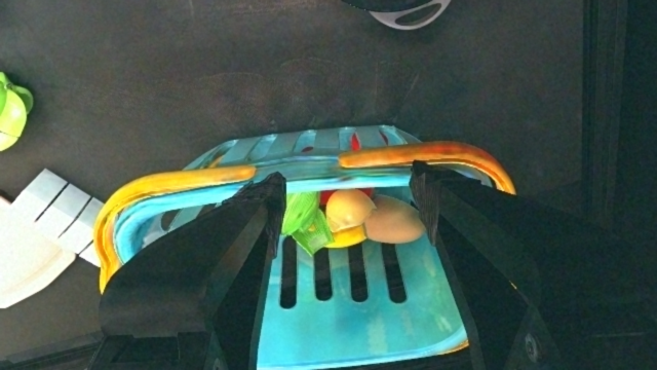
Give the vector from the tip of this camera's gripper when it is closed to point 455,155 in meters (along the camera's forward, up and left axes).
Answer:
(0.070, 0.013, -0.062)

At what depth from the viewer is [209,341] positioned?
0.240 ft

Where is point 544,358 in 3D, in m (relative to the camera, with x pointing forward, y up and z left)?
(0.073, -0.031, -0.039)

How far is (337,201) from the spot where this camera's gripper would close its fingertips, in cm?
18.4

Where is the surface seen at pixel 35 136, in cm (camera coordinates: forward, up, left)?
(34.4, 4.1, 24.7)

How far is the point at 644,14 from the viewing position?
0.282 metres

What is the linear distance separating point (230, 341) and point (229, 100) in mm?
256

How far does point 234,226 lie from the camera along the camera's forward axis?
0.326 feet

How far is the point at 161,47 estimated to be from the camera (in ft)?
1.002

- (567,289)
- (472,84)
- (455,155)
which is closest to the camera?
(567,289)

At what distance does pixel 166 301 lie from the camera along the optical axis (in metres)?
0.073

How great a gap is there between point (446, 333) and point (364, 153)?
6.75 inches

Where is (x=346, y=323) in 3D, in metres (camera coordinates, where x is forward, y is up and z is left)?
(0.343, -0.116, -0.015)

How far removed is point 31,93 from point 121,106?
2.68 inches

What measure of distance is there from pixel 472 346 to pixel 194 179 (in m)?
0.168

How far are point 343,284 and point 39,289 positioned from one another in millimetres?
328

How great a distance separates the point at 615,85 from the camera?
31.4 cm

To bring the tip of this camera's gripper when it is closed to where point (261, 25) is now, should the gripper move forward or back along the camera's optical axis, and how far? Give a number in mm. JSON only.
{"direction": "forward", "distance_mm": 149}

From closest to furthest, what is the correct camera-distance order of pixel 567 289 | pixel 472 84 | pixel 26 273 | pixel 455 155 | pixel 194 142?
pixel 567 289 < pixel 455 155 < pixel 472 84 < pixel 194 142 < pixel 26 273

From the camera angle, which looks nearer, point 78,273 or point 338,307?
point 338,307

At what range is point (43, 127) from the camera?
340mm

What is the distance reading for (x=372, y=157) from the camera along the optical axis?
0.738 feet

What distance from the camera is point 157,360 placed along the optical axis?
0.235 feet

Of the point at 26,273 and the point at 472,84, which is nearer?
the point at 472,84

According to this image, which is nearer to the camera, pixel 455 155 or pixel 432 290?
pixel 455 155

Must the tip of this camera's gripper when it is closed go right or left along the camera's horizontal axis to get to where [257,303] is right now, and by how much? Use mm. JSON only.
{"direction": "left", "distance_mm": 27}

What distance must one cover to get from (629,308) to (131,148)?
1.191 ft
